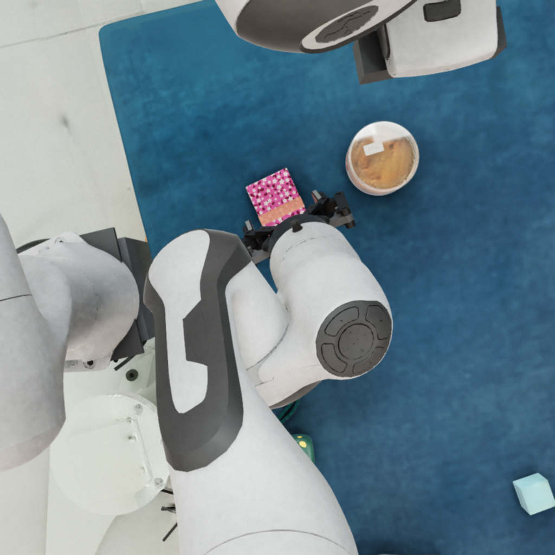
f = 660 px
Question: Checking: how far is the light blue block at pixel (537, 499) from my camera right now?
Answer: 0.843 m.

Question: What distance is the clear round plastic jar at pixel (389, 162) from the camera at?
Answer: 0.823 m.

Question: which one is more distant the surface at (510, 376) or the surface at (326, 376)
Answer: The surface at (510, 376).

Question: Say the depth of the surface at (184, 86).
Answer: 0.873 m.

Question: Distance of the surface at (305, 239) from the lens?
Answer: 0.646 m.

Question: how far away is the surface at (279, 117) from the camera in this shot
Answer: 0.873 m.

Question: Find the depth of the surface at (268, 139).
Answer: 0.873 m.

